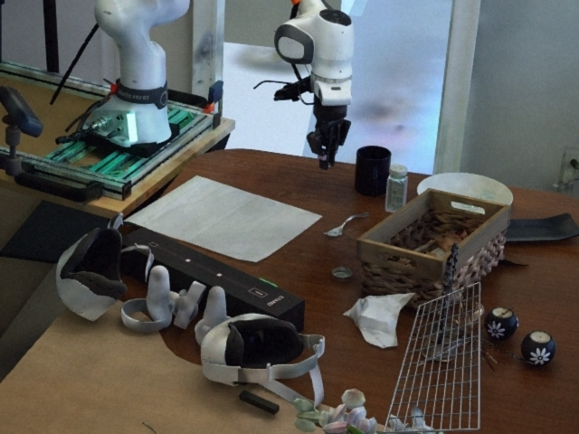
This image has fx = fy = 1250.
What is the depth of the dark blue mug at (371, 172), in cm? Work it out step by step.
True span ≈ 12.3 cm
Endpoints: (370, 196), (374, 145)
Span in pixels = √((374 − 370)² + (196 − 145)²) = 51 px
Distance from the camera = focal length × true span ÷ span in pixels = 1250 × 12.3 ÷ 51 = 301.5 cm
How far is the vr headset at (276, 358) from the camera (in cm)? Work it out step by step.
True span ≈ 21.5 cm
Endpoints: (204, 337), (320, 372)
Span in pixels = √((320 − 204)² + (372 − 337)²) = 121 px
Distance from the camera = focal length × true span ÷ span in pixels = 1250 × 21.5 ÷ 121 = 222.1 cm
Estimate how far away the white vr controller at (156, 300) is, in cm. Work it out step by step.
True span ≈ 11.0 cm
Endpoints: (132, 329), (170, 285)
Span in pixels = √((170 − 132)² + (329 − 285)²) = 58 px
Distance from the camera = focal length × true span ÷ span in pixels = 1250 × 11.0 ÷ 58 = 237.1 cm
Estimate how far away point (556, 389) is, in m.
2.253
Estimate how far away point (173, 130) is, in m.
3.160
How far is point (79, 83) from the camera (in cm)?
344.9
